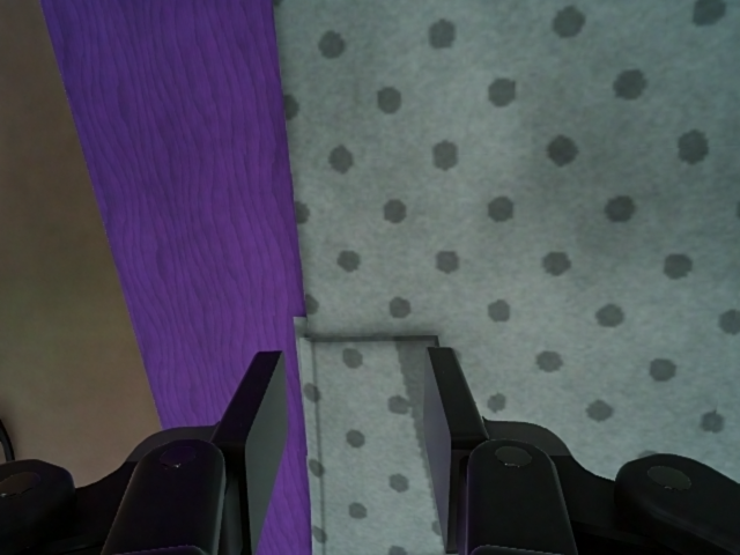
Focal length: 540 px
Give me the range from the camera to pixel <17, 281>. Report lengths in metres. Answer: The depth is 0.350 m.
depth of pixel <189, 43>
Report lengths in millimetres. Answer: The depth is 191 mm.
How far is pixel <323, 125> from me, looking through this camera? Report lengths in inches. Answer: Looks like 7.2 in.
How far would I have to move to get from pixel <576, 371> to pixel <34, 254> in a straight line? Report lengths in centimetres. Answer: Approximately 32.6 cm.
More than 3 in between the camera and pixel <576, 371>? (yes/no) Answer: yes
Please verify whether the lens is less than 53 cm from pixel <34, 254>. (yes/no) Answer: yes
